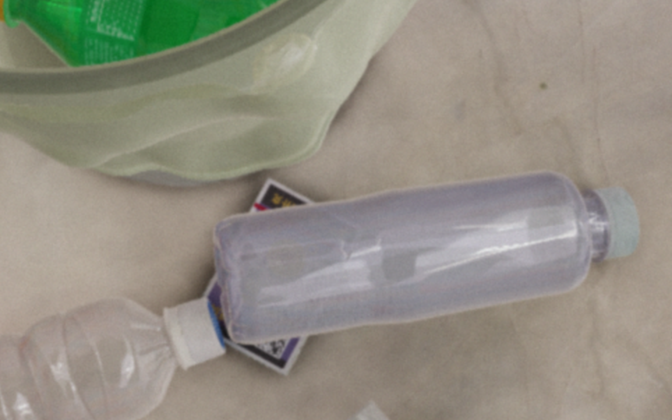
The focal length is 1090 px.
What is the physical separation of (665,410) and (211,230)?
26.2cm

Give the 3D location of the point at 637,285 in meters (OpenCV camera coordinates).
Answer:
(0.164, 0.041, 0.589)

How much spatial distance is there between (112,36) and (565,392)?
0.980 ft

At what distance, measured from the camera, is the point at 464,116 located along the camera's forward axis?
0.602 metres

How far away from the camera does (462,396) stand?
58.0 centimetres

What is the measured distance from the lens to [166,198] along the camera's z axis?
0.594 m

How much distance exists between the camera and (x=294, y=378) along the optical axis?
1.905 ft

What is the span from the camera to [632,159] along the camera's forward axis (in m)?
0.599

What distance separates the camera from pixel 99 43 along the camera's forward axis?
540 millimetres

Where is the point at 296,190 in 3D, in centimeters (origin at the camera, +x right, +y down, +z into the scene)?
(-2.2, -1.1, 59.5)

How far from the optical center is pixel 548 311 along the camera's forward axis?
1.924ft

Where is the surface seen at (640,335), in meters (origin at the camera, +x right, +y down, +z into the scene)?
(0.164, 0.068, 0.585)

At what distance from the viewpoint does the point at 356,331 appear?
0.584 metres

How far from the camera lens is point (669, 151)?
59.9cm
